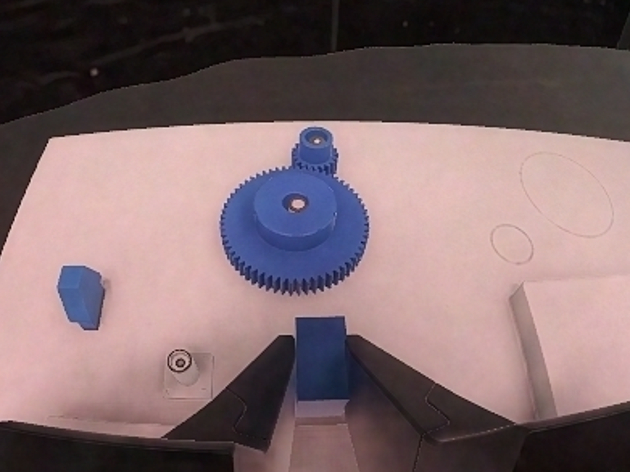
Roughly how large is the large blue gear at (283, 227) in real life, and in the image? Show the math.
True size ≈ 6.1 cm
Edge pixels: (220, 215), (366, 244)
Apparent size = sqrt((366 - 220)^2 + (244 - 215)^2) = 149 px
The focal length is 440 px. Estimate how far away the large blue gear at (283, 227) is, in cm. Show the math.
Distance = focal length * true size / apparent size = 440 * 6.1 / 149 = 18.0 cm
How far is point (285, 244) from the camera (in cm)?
16.8
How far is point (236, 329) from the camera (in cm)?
16.4
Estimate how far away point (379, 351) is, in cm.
9.1
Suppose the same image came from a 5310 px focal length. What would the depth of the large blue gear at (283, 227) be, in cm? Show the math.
Distance = focal length * true size / apparent size = 5310 * 6.1 / 149 = 217.4 cm
